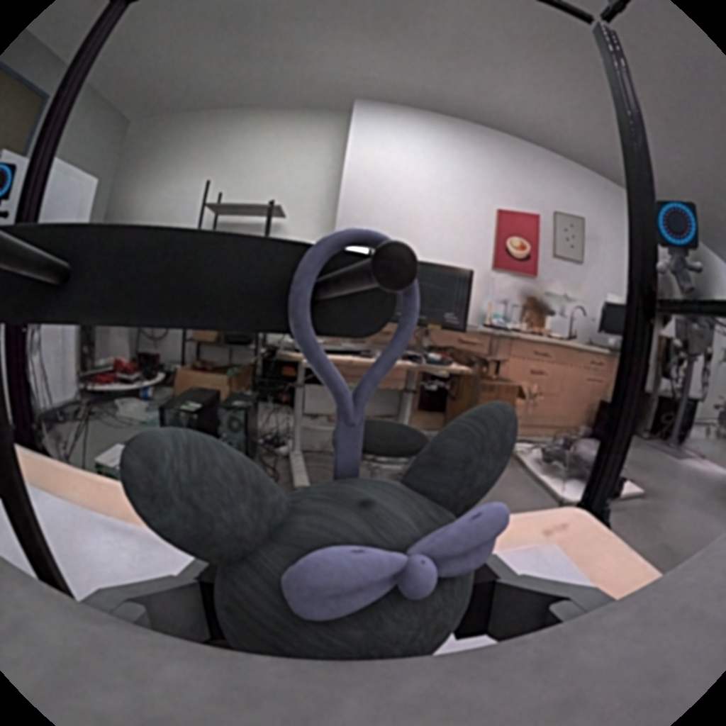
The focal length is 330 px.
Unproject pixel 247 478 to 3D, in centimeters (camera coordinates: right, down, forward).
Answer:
(-1.9, 1.9, 4.8)

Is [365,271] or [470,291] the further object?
[470,291]

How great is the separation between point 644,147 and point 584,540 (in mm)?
1210

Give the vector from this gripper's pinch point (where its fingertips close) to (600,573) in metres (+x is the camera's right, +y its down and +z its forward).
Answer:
(0.229, 0.138, 0.131)

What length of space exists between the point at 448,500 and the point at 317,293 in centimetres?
5.6

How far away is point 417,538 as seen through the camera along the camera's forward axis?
0.05 m

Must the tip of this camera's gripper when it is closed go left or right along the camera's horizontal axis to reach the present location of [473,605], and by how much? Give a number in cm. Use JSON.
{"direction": "right", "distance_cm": 3.0}

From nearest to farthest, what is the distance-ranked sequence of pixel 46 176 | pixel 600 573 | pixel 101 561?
pixel 101 561 → pixel 600 573 → pixel 46 176

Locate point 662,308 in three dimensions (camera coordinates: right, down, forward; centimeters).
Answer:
(84.3, -15.5, 64.0)

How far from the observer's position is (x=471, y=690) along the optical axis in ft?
0.07

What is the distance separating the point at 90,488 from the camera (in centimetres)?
24.6

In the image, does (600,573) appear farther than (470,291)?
No

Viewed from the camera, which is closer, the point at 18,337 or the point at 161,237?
the point at 161,237

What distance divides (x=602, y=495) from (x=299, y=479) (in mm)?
1181

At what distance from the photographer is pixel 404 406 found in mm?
1754

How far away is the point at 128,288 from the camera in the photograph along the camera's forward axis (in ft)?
0.20

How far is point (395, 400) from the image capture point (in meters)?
1.79

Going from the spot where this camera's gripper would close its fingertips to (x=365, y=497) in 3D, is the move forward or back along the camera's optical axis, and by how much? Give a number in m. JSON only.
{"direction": "back", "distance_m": 0.018}

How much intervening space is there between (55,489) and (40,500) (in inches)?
2.29

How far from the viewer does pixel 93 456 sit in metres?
1.25

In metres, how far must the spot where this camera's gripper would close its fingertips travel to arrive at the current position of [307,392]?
1.60

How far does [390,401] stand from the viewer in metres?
1.78

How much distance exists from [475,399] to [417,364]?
68.7 cm

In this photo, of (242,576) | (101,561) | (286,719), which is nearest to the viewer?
(286,719)

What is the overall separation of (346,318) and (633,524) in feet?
6.33

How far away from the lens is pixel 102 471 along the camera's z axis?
0.93 metres

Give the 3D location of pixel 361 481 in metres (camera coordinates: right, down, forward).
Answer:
(0.000, 0.025, 0.065)
